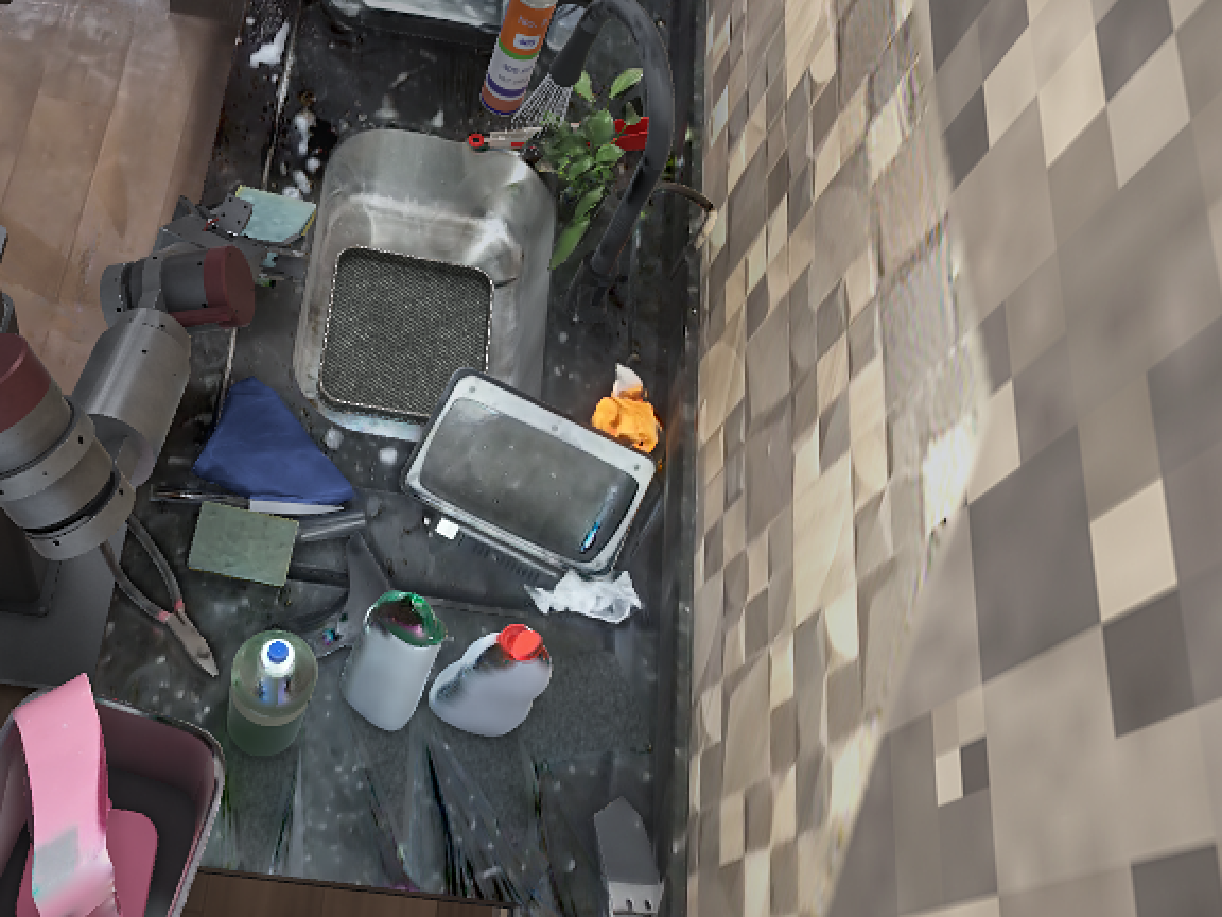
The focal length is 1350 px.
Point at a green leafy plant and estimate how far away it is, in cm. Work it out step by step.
Position in the image: (597, 168)
Opposite edges: (526, 141), (617, 178)
Size in the image = sqrt((617 - 526)^2 + (178 - 141)^2) = 98 px
True size: about 12.4 cm
Distance from the camera = focal length * true size / size in the image = 1350 * 12.4 / 98 = 170.8 cm
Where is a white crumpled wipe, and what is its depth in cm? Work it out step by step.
Position in the image: (597, 603)
Opposite edges: (530, 596), (635, 596)
Size in the image = 635 - 530 = 105 px
True size: about 12.3 cm
Distance from the camera = focal length * true size / size in the image = 1350 * 12.3 / 105 = 158.1 cm
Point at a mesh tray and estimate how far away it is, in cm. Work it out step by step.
Position in the image: (380, 313)
Opposite edges: (324, 325), (489, 351)
Size in the image = sqrt((489 - 324)^2 + (351 - 325)^2) = 167 px
True size: about 22.9 cm
Distance from the camera = focal length * true size / size in the image = 1350 * 22.9 / 167 = 185.1 cm
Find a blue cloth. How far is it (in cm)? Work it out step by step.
Position in the image: (268, 465)
Opposite edges: (218, 423), (352, 486)
Size in the image = sqrt((352 - 218)^2 + (486 - 423)^2) = 148 px
True size: about 16.4 cm
Distance from the camera = focal length * true size / size in the image = 1350 * 16.4 / 148 = 149.6 cm
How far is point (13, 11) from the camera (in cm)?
283.0
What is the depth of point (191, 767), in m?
1.163
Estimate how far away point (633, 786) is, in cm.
145.3
